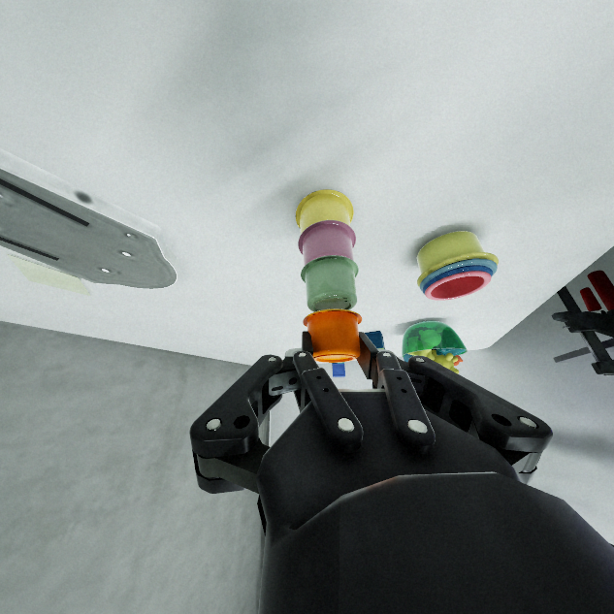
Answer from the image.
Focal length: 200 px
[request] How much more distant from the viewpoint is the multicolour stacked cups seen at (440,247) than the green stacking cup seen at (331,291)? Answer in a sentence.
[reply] My estimate is 8.7 cm.
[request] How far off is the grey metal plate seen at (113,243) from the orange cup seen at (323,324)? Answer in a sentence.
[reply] They're about 27.6 cm apart.
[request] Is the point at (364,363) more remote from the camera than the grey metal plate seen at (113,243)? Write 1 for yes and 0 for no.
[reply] 0
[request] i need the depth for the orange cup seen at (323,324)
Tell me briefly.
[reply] Around 15.0 cm.
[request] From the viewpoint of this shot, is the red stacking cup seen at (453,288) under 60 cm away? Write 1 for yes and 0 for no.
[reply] 1
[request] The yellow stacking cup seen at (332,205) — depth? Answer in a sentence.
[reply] I'd say 19.3 cm.
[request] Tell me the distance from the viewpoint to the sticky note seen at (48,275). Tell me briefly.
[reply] Roughly 32.7 cm from the viewpoint.
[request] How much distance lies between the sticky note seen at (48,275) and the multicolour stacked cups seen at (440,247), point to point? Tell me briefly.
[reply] Looks like 60.2 cm.
